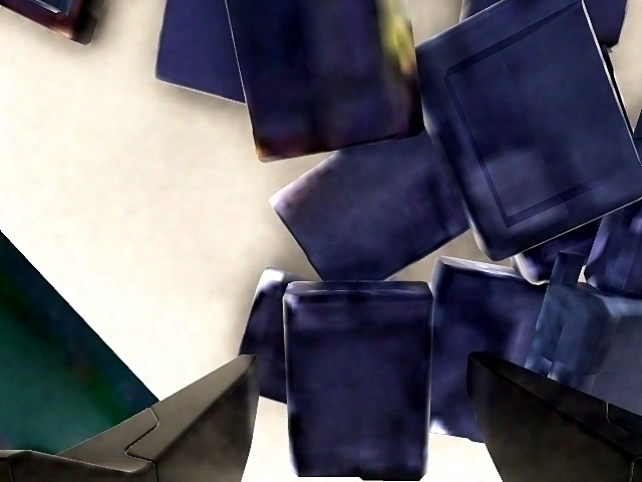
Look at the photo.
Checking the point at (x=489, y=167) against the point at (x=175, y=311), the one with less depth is the point at (x=489, y=167).
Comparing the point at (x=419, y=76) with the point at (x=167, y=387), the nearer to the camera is the point at (x=419, y=76).
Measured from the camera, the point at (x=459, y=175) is 8.7 centimetres away.
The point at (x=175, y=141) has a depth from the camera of 11.7 centimetres.
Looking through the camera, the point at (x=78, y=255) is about 12.6 centimetres away.
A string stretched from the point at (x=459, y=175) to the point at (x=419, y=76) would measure 2.1 centimetres.
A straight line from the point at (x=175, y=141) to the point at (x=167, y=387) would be 7.4 centimetres long.
